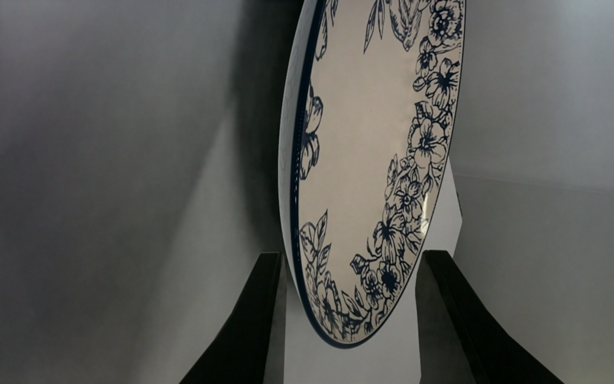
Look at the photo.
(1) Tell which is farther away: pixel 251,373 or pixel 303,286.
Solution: pixel 303,286
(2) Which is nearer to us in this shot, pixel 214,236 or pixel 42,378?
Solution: pixel 42,378
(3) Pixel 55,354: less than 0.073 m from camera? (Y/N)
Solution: N
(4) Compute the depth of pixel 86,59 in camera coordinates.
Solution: 0.123 m
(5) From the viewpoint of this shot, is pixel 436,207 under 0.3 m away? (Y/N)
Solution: N
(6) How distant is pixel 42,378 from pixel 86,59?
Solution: 0.075 m
